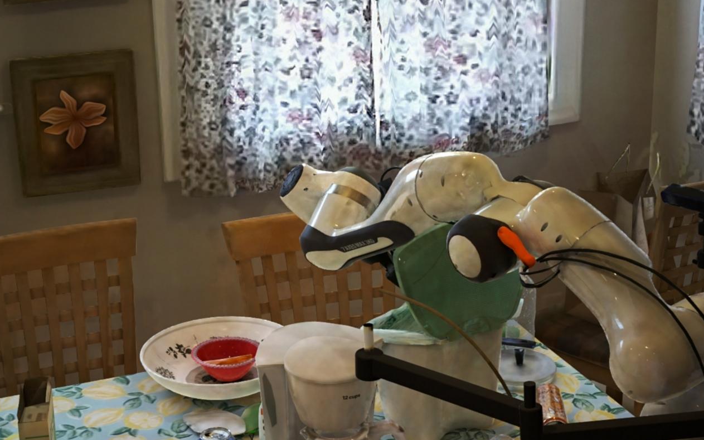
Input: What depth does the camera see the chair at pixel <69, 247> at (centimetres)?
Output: The depth is 309 cm.
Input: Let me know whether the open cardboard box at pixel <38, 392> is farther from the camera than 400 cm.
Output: no
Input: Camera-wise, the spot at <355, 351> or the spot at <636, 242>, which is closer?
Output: The closer one is the spot at <355, 351>.
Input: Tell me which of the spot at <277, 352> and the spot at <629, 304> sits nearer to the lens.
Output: Closer: the spot at <629, 304>
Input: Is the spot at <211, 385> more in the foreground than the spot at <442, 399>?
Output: no
